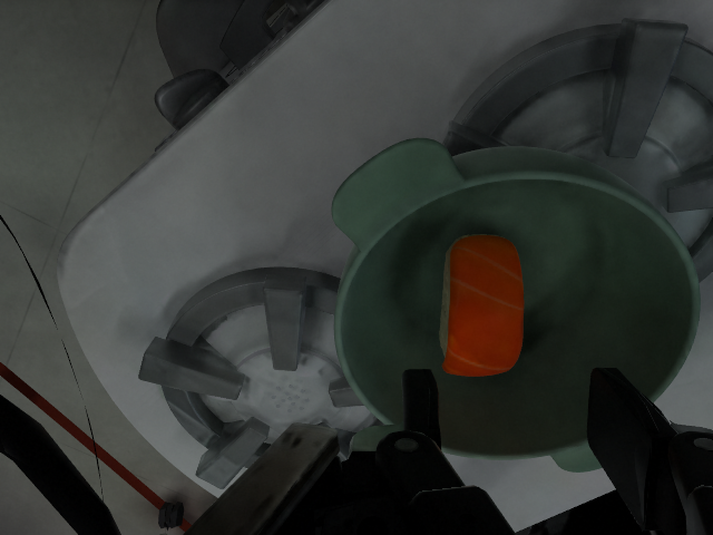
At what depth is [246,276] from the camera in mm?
294

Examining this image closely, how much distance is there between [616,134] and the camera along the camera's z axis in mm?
231

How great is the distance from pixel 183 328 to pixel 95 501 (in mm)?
206

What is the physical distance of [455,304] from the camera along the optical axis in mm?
225

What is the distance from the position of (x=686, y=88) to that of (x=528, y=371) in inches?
4.93

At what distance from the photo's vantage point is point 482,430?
0.827 feet

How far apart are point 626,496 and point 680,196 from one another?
0.467 feet

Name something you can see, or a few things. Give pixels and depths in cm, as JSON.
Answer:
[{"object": "salmon sushi toy", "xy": [484, 290], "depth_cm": 22.4}]

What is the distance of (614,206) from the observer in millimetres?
225

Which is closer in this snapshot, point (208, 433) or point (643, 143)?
point (643, 143)

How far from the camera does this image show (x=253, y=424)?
12.73 inches

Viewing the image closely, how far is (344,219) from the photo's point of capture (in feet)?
0.633

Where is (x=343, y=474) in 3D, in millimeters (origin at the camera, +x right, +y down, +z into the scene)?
(-2, 39, 122)

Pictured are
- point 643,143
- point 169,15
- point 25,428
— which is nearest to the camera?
point 25,428

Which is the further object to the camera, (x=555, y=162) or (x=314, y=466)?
(x=555, y=162)

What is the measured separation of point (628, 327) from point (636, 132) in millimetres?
72

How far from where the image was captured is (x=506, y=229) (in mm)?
242

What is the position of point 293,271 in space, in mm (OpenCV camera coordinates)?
(-29, 2, 294)
